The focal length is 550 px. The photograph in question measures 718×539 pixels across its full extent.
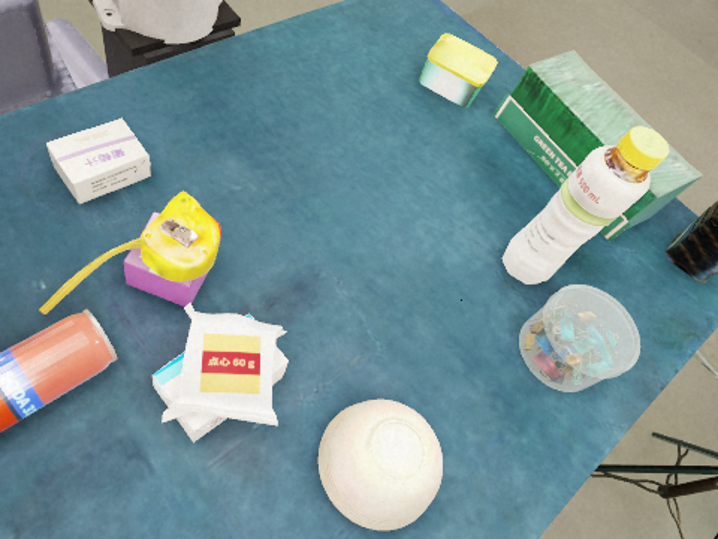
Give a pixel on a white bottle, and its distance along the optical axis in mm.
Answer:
(593,187), 551 mm

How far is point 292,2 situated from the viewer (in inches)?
80.04

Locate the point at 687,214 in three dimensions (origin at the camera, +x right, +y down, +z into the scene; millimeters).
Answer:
(469, -79, 834)

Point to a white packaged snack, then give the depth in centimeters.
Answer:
(240, 372), 46.5 centimeters

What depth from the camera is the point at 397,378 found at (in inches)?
22.71

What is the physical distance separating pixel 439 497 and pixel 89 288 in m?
0.40

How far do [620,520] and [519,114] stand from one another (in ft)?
3.44

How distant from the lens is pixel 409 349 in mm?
598

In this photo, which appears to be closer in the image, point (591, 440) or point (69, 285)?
point (69, 285)

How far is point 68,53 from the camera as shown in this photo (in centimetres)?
112.7

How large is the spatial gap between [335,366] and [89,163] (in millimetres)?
334

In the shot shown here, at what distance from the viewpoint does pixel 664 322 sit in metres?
0.71

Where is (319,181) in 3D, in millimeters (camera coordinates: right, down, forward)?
(-50, -109, 683)

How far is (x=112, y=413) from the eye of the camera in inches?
18.93

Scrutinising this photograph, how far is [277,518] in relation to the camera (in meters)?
0.48

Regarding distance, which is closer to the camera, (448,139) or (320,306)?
(320,306)

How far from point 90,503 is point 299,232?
13.51 inches

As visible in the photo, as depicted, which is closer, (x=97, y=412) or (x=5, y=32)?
(x=97, y=412)

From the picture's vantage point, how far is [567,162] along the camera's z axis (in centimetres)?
76.6
